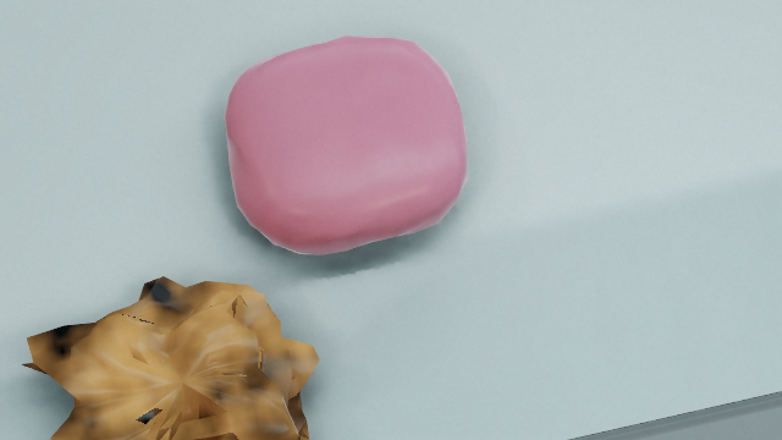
**Jaw opening for the pink case at pixel (325, 159)?
a) 0.08 meters
b) 0.04 meters**
a) 0.08 meters

